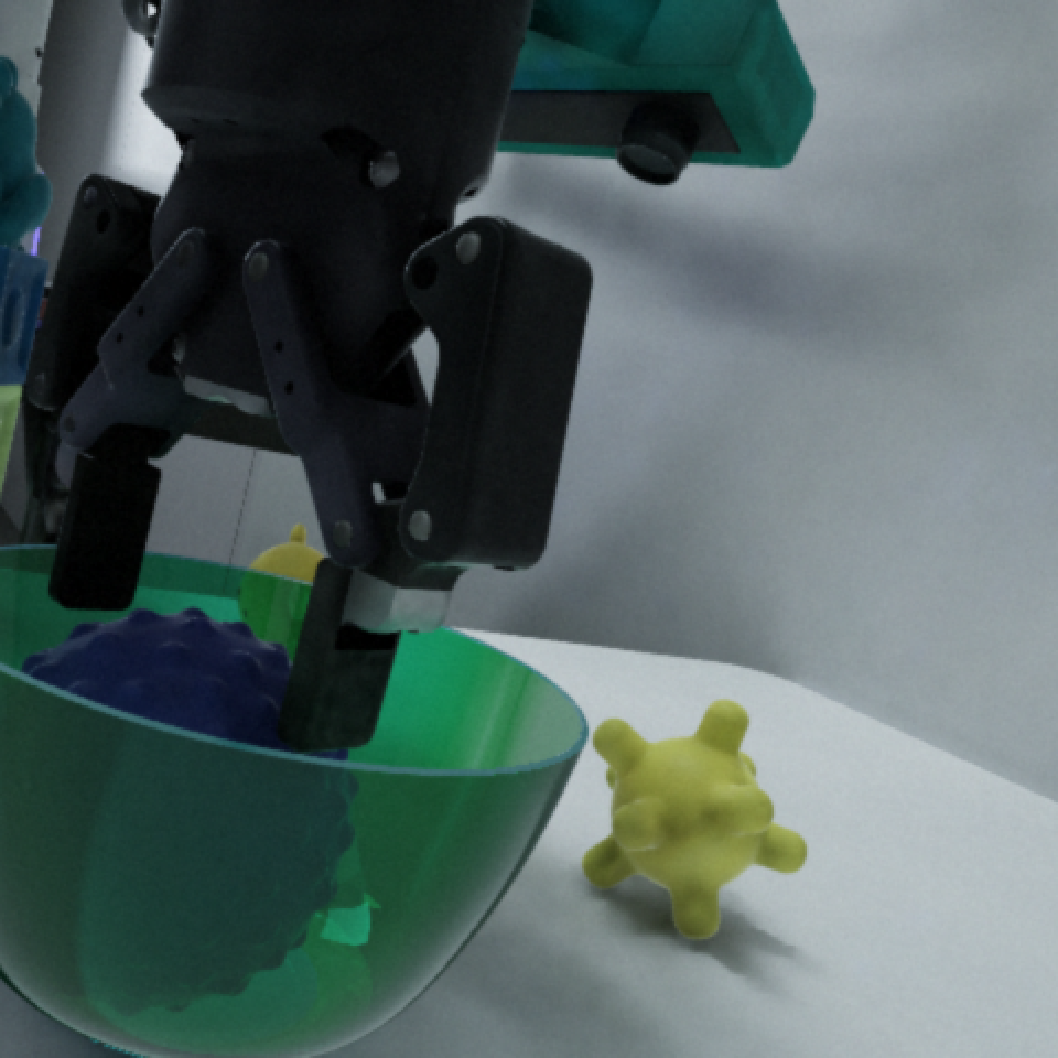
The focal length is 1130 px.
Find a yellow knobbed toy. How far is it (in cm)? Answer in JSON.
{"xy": [673, 814], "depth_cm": 35.3}
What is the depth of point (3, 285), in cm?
42.6
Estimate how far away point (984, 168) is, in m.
0.787
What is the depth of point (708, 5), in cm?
24.9
